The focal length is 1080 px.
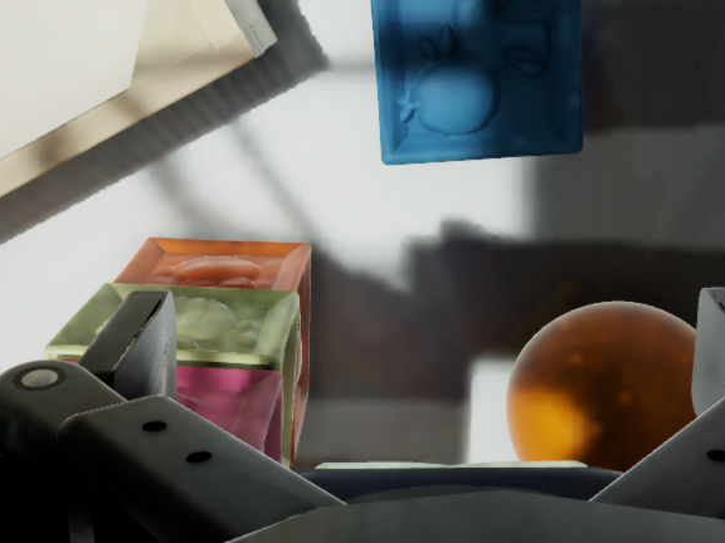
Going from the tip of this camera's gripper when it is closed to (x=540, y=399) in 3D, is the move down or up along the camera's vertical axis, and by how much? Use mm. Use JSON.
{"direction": "down", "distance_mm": 28}

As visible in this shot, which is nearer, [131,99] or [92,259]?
[131,99]

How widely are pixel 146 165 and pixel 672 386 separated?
174 millimetres

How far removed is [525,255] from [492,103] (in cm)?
7.9

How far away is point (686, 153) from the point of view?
336mm

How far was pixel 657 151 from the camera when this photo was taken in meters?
0.336

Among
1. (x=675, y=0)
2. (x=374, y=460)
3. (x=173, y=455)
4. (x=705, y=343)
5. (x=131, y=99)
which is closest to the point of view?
(x=173, y=455)

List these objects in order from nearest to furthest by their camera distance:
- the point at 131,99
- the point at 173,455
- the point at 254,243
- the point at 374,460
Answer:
1. the point at 173,455
2. the point at 131,99
3. the point at 254,243
4. the point at 374,460

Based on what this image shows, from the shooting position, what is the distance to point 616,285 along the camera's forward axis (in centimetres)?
34.9

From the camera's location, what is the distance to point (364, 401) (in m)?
0.364

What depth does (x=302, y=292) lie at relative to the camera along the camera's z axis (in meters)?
0.346

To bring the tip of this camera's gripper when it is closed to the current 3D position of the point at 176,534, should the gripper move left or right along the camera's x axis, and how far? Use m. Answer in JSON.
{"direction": "left", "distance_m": 0.028}

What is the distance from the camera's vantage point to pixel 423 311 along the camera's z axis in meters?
0.354

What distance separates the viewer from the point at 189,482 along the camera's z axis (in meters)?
0.096

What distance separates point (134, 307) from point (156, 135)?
0.607 ft

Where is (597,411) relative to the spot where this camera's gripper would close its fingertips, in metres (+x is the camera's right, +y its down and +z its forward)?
(0.051, 0.030, 0.104)

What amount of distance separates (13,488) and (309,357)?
231 mm

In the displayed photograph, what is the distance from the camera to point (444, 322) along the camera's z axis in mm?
355

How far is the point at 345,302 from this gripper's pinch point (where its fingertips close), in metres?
0.167

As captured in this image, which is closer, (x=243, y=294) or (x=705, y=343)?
(x=705, y=343)

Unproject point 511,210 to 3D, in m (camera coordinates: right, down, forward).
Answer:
(0.048, -0.020, 0.343)

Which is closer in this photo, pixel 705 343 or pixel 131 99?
pixel 705 343

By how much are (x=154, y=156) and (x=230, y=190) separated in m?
0.026

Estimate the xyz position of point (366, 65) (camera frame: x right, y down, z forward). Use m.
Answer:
(0.001, -0.063, 0.331)

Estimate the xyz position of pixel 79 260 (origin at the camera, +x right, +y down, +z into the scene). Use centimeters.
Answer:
(-9.1, -0.3, 35.3)

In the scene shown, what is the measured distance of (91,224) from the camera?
349mm

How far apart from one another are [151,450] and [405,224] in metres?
0.248
